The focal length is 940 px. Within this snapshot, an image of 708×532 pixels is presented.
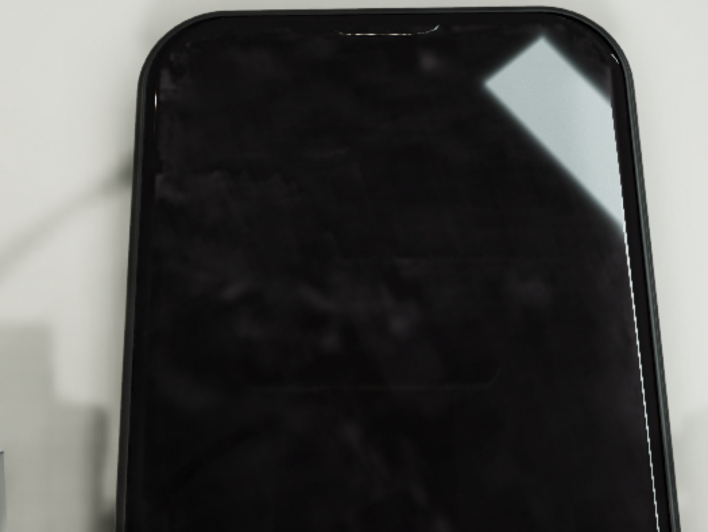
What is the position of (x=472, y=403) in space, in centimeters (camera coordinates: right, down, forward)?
(1.8, 2.0, 13.9)

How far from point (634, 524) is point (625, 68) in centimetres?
7.2

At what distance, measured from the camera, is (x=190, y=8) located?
172 millimetres

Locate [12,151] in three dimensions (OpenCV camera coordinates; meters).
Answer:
(-0.060, -0.020, 0.164)

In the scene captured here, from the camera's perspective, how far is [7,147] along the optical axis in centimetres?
16.4

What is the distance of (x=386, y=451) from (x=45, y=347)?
0.196 feet

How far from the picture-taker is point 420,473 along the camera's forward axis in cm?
13.6

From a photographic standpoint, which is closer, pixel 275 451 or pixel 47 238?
pixel 275 451

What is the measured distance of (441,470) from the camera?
0.136 metres

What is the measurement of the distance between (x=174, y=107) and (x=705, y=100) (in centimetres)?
9.3

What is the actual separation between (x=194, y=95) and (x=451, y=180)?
4.4cm

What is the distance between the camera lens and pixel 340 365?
140 mm

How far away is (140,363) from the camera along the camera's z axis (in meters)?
0.140

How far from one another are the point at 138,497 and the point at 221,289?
0.108 feet

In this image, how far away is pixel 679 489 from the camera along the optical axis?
0.148 m

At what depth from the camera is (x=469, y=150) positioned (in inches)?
5.91

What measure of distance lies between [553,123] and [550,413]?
0.046 m

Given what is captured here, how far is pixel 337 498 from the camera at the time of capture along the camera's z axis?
13.5 cm

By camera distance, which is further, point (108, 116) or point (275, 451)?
point (108, 116)

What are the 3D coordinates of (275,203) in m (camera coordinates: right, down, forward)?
(-0.012, -0.010, 0.147)
